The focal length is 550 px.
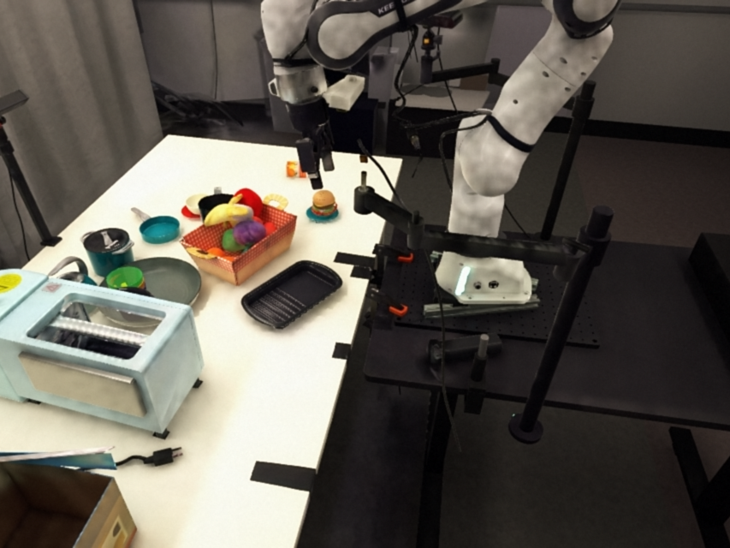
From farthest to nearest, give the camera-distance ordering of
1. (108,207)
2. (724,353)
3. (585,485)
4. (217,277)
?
1. (585,485)
2. (108,207)
3. (217,277)
4. (724,353)

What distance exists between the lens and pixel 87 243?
4.533ft

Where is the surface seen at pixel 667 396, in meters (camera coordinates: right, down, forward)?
(0.608, 0.245, 1.135)

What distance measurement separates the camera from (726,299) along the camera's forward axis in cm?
128.0

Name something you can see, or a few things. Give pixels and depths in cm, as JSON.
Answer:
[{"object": "teal cooking pot", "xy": [115, 241], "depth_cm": 138.8}, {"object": "plush banana", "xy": [216, 215], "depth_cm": 141.1}, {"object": "light blue toaster oven", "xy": [121, 362], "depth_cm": 91.9}, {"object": "purple plush fruit", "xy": [246, 237], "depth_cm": 142.0}, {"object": "black tray", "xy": [300, 280], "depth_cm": 142.9}]

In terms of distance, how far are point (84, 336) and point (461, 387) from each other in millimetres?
805

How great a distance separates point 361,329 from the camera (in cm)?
241.5

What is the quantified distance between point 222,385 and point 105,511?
38.2 centimetres

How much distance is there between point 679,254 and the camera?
4.949ft

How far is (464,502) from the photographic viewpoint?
1.805 meters

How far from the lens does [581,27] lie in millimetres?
889

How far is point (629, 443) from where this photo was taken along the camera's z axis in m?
2.010

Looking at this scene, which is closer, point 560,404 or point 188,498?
point 188,498

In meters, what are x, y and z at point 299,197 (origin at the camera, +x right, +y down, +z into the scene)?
(-0.213, -0.246, 1.763)

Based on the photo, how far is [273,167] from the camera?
1918 mm

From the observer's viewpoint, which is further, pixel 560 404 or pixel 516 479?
pixel 516 479

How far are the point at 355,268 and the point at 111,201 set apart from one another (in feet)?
2.740

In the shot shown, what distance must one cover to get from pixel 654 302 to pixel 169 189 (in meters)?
1.443
